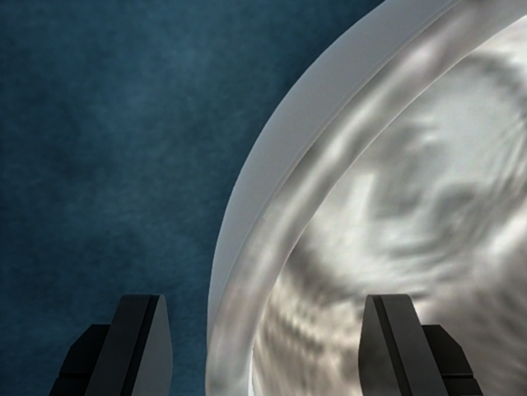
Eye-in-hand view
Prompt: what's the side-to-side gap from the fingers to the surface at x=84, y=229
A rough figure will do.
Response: Roughly 0.04 m to the left.

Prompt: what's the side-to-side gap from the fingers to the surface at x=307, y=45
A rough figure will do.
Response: Roughly 0.01 m to the right.

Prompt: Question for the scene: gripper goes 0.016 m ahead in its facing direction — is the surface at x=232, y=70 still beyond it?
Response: Yep.

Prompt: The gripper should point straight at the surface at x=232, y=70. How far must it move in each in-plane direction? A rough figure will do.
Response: Slide 0.01 m to the left and 0.04 m up.

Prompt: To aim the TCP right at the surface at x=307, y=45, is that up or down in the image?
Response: Move the hand up.

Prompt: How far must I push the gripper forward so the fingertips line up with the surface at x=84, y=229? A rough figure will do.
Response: Still 0.03 m.

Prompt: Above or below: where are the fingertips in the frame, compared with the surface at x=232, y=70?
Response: The fingertips appear below the surface at x=232, y=70 in the frame.

